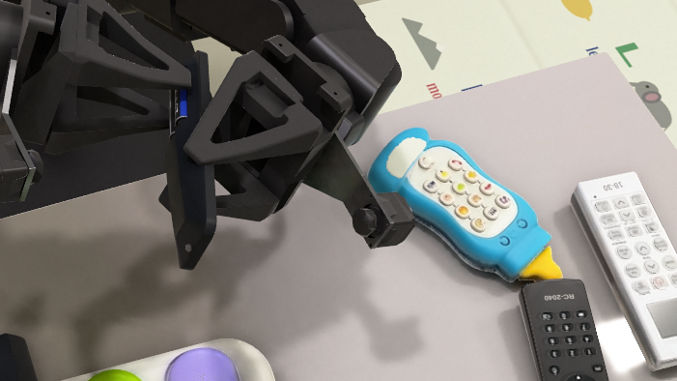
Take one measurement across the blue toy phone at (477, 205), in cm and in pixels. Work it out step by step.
Real size ≈ 6.4 cm
Endpoints: (448, 244), (497, 181)
Size in pixels = √((497 − 448)² + (244 − 181)²) = 80 px
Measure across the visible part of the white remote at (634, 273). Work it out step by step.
Real size ≈ 5.6 cm
Endpoints: (610, 286), (676, 253)
Size in pixels = √((676 − 610)² + (286 − 253)²) = 74 px
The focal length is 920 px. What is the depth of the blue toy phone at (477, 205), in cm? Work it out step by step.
Distance from the camera = focal length × real size ÷ size in pixels = 920 × 6.4 ÷ 80 = 73.6 cm
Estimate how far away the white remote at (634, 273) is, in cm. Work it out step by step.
Distance from the camera = focal length × real size ÷ size in pixels = 920 × 5.6 ÷ 74 = 69.6 cm
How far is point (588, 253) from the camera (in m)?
0.724
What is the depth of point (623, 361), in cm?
67.8
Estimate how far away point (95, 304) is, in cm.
68.9
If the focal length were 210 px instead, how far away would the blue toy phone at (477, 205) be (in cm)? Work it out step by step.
Distance from the camera = focal length × real size ÷ size in pixels = 210 × 6.4 ÷ 80 = 16.8 cm
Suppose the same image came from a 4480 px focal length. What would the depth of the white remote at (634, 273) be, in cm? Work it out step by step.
Distance from the camera = focal length × real size ÷ size in pixels = 4480 × 5.6 ÷ 74 = 339.0 cm
